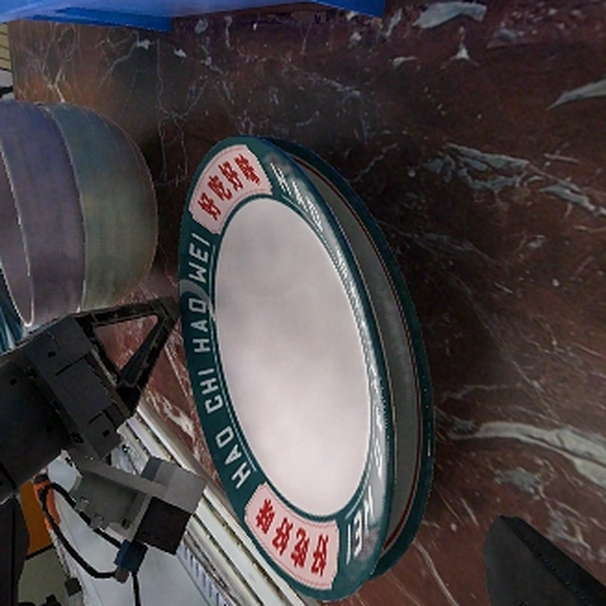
(1) What's the distance from the claw tips to the white plate located at (254, 275)?
[A] 6 inches
[B] 4 inches
[C] 2 inches
Solution: [A]
(2) sideways and vertical correction to aim the gripper at the purple bowl located at (37, 173)?
[A] 5 inches right, 1 inch up
[B] 5 inches right, 1 inch down
[C] 5 inches left, 1 inch up
[D] 5 inches left, 1 inch down
Solution: [C]
(3) lateral/vertical alignment correction for the spot at (566, 284)
[A] 4 inches right, 1 inch down
[B] 4 inches left, 1 inch down
[C] 4 inches right, 1 inch up
[D] 4 inches left, 1 inch up
Solution: [C]
(4) In order to align with the green bowl located at (125, 236), should the arm translate left or right?
[A] right
[B] left
Solution: [B]
(5) Say how far the tool tip is from the spot at (267, 212).
[A] 10 inches
[B] 6 inches
Solution: [B]
